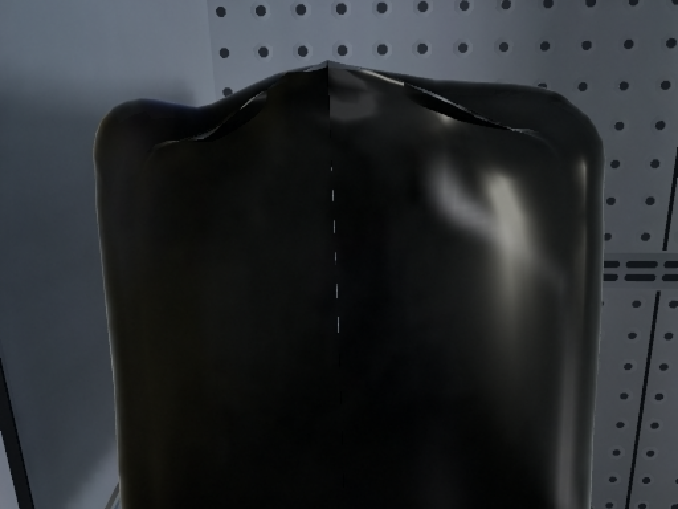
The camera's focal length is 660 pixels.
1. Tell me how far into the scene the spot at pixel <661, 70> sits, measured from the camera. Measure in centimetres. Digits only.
41
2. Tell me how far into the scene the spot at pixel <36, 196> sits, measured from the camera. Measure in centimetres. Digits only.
19
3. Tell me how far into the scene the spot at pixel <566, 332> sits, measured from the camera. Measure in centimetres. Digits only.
7
